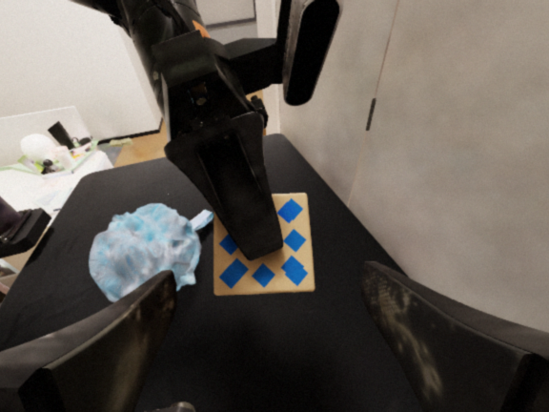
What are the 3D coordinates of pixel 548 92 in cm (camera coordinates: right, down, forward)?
(17.8, -7.5, 16.7)

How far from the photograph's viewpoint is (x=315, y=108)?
18.84 inches

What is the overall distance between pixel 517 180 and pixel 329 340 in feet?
0.75

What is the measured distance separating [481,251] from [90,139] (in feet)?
6.02

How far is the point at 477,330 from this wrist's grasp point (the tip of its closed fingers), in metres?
0.08

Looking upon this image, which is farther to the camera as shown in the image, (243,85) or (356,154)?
(356,154)

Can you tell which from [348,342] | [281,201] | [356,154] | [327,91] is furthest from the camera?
[327,91]

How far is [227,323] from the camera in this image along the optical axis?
284 millimetres

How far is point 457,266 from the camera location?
25.9 centimetres

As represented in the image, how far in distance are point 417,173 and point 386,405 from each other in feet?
0.80

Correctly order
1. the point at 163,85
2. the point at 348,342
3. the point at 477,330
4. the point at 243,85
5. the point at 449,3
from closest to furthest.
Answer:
the point at 477,330
the point at 163,85
the point at 243,85
the point at 449,3
the point at 348,342

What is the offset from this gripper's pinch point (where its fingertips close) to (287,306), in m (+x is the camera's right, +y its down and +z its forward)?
(0.018, 0.095, 0.181)

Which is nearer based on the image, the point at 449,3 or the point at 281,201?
the point at 281,201

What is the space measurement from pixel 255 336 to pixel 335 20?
303 millimetres

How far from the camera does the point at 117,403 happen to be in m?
0.07

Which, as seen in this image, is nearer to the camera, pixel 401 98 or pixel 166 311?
pixel 166 311

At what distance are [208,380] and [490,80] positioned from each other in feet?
1.25

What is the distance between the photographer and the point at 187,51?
0.08 m

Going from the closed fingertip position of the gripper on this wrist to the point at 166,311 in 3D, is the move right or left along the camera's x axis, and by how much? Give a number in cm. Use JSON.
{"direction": "left", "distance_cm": 4.8}

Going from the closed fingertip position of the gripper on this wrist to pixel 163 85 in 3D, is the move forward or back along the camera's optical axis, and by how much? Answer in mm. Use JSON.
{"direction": "back", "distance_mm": 21}

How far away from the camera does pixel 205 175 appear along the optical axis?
11.2 cm

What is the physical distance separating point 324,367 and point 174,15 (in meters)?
0.33

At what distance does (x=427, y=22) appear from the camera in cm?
22.9

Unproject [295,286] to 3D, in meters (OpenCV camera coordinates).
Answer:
(0.010, 0.044, 0.124)

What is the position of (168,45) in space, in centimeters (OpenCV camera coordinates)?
(-4.1, -6.1, 8.1)

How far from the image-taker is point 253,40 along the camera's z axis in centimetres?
15.3

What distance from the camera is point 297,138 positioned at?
61.6 cm
